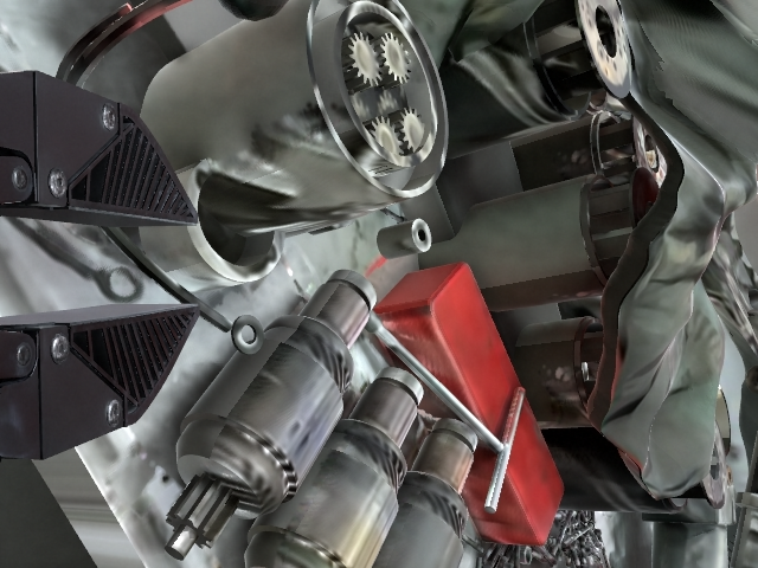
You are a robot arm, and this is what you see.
Question: How far is the starter armature located at 258,424 from the end of the gripper fingers?
a: 10.8 cm
b: 20.9 cm
Answer: a

Question: How far should the end effector advance along its axis to be level with pixel 276,147?
a: 5.2 cm
b: 11.1 cm
c: 23.4 cm
d: 2.5 cm
Answer: a

Question: Is the gripper pointing at pixel 276,147 tightly enough, meaning within 2 cm?
a: Yes
b: No
Answer: b

Question: What three-part shift, in the hand's frame, reaches pixel 450,549?
a: right by 7.5 cm, then down by 14.7 cm, then forward by 17.6 cm
b: left by 7.5 cm, then up by 14.7 cm, then forward by 17.6 cm
c: left by 7.5 cm, then down by 14.7 cm, then forward by 17.6 cm
d: right by 7.5 cm, then up by 14.7 cm, then forward by 17.6 cm
Answer: a

Question: How far must I translate sideways so my jaws align with pixel 515,97?
a: right by 10.8 cm
b: left by 10.8 cm
Answer: a

Question: What is the projected distance from the fingertips to pixel 515,97 along the approach direction?
a: 8.6 cm
b: 13.9 cm
c: 22.6 cm
Answer: c

